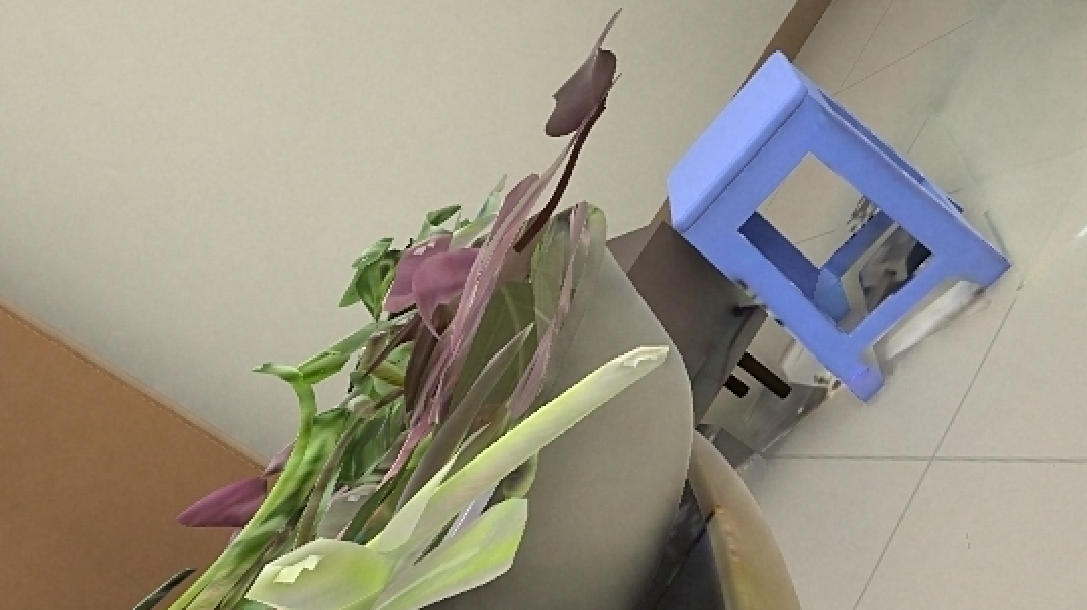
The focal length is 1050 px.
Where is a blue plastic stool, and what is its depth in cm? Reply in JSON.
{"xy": [786, 291], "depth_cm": 169.6}
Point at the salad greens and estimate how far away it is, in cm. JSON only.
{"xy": [506, 277], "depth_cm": 25.1}
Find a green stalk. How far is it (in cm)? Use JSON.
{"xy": [623, 374], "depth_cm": 16.0}
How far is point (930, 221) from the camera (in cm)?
163.5
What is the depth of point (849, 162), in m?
1.595
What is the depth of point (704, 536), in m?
0.240
